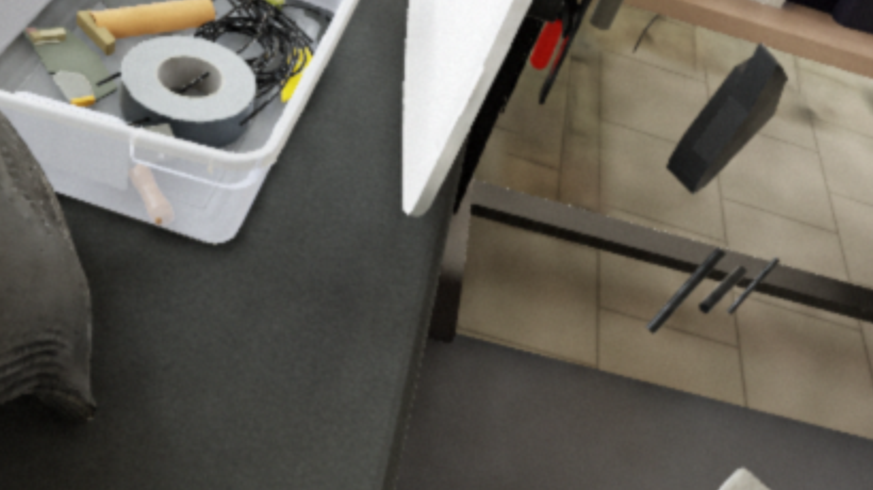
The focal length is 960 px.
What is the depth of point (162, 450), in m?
0.875
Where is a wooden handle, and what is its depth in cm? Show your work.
Location: (113, 24)
Opposite edges: (85, 34), (214, 18)
Size in the image = sqrt((214 - 85)^2 + (34 - 18)^2) = 130 px
True size: about 16.9 cm
Depth = focal length * true size / size in the image = 960 * 16.9 / 130 = 124.8 cm
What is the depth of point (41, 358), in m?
0.748
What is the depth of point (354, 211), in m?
1.143
